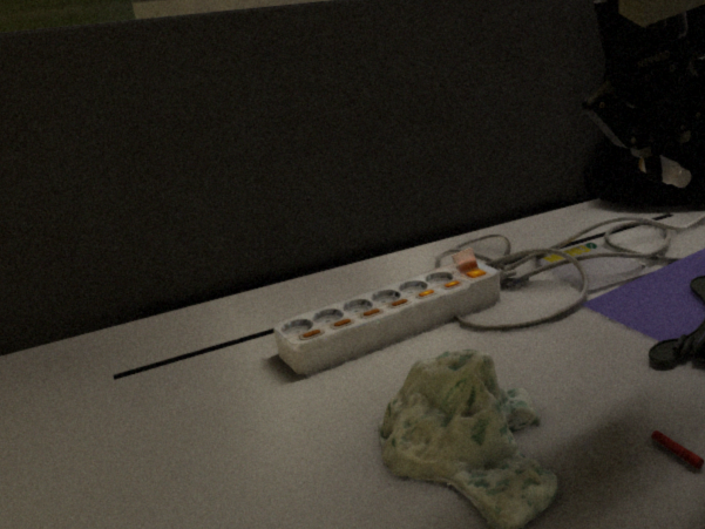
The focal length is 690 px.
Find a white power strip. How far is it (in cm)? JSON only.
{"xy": [415, 299], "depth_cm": 87.8}
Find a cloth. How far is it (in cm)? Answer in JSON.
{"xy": [481, 459], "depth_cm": 62.6}
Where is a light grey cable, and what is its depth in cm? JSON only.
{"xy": [584, 284], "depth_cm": 93.7}
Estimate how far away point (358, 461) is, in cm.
65.6
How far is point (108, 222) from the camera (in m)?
0.936
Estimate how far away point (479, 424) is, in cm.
62.1
